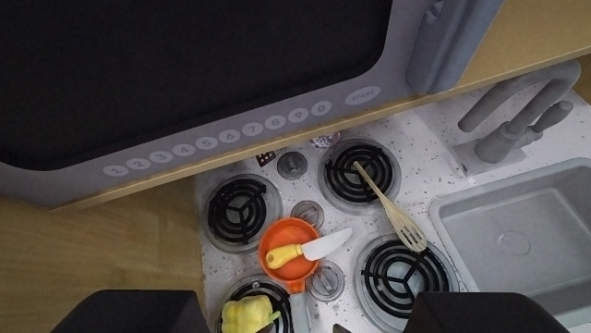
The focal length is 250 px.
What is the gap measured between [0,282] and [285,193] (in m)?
0.32

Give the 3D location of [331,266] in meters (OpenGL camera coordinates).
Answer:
(0.051, -0.143, -0.363)

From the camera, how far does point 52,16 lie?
0.10 meters

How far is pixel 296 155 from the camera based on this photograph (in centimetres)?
44.4

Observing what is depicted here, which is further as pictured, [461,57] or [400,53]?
[400,53]

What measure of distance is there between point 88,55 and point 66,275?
172mm

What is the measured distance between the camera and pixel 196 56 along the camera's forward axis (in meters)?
0.12

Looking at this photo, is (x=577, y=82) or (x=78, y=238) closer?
(x=78, y=238)

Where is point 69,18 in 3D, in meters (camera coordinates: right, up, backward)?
(-0.087, 0.057, -0.098)

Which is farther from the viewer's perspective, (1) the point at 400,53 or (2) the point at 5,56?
(1) the point at 400,53

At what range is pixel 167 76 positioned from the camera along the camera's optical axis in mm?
129

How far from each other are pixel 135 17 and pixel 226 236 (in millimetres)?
339

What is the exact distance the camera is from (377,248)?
353mm

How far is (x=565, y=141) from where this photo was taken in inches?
15.62

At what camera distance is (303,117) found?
0.570 feet

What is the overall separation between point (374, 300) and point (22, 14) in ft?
1.25

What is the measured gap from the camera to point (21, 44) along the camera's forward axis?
10.1 centimetres
